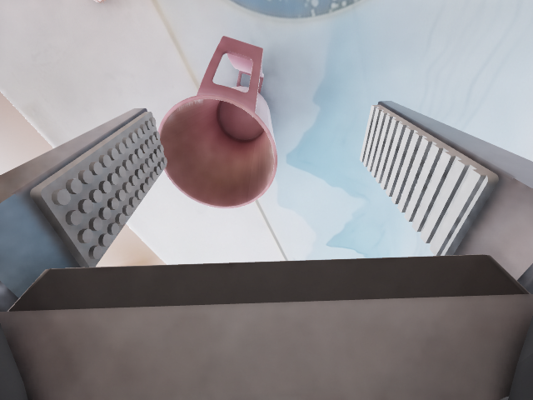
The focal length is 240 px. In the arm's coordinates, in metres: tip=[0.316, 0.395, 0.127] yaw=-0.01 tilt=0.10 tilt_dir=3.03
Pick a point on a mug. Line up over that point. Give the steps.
Mug: at (224, 152)
Going straight down, the gripper lands at: (277, 79)
Error right in the picture ≈ -0.046 m
Error up in the picture ≈ -0.055 m
Picture right, in the arm's axes = (cos(yaw), sin(yaw)) = (cos(-0.01), sin(-0.01)) = (1.000, -0.010)
Picture up, in the arm's axes = (-sin(yaw), cos(yaw)) = (0.010, 1.000)
Move = error right × picture right + error up × picture up = -0.046 × (1.000, -0.010) + (-0.055) × (0.010, 1.000) = (-0.047, -0.055) m
Goal = tip + move = (0.316, 0.395) + (-0.047, -0.055) = (0.269, 0.340) m
Distance to move = √((-0.047)² + (-0.055)²) = 0.072 m
Lined up already (within 0.02 m)? 0.072 ≥ 0.02, so no
